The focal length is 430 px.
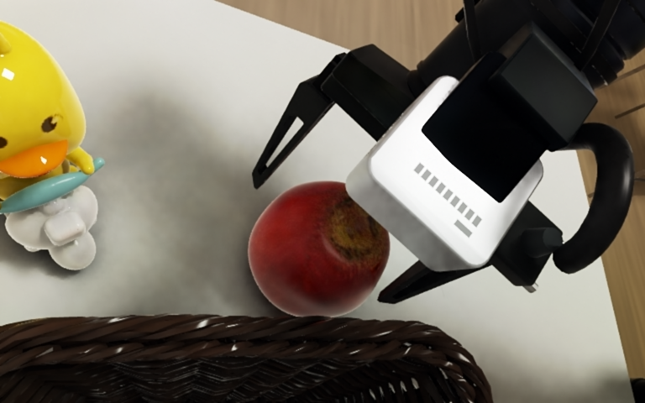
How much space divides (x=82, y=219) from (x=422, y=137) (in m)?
0.172

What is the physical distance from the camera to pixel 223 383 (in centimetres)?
17.9

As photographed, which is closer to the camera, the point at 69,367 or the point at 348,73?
the point at 69,367

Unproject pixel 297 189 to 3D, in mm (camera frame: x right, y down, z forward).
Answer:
(-14, -7, 236)

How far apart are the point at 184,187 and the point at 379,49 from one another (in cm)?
14.3

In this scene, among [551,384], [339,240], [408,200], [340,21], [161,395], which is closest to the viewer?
[408,200]

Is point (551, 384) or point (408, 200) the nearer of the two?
point (408, 200)

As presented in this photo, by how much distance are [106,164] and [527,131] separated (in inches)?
9.04

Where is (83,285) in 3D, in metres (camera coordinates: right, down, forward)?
(-0.126, 0.044, 0.227)

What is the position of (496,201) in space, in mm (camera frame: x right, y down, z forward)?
(47, 0, 115)

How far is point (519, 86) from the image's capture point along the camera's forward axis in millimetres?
114

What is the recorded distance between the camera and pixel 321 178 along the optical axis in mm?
313

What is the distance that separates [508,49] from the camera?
0.429 ft

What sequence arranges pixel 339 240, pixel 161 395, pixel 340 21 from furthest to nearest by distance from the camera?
1. pixel 340 21
2. pixel 339 240
3. pixel 161 395

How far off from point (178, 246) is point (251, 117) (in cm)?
10.8

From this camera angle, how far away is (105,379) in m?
0.159

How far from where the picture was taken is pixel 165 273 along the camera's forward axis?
0.806 ft

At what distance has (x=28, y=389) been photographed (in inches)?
5.63

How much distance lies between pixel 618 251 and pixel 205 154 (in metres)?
1.841

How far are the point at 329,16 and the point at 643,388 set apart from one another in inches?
54.40

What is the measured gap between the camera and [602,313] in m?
0.383

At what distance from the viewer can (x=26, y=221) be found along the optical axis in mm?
193

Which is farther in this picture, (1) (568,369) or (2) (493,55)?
(1) (568,369)
